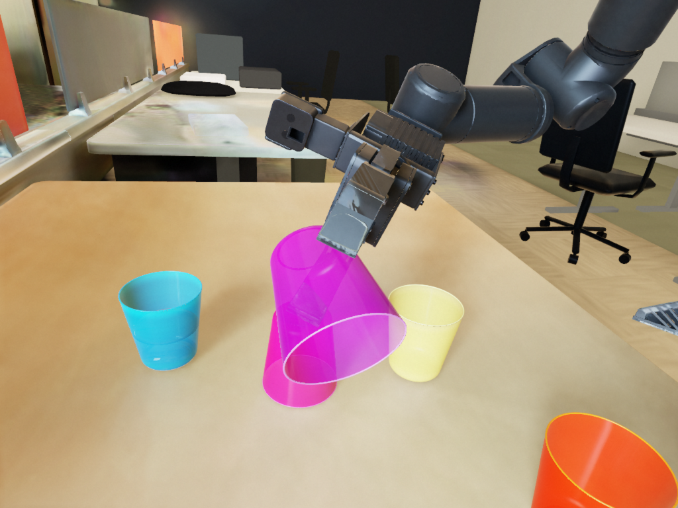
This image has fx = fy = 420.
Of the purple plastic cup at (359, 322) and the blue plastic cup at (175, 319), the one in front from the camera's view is the purple plastic cup.
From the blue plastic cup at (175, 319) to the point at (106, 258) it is 31.9 cm.
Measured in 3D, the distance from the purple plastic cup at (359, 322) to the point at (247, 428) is 17.0 cm.
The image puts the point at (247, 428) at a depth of 38.2 cm.
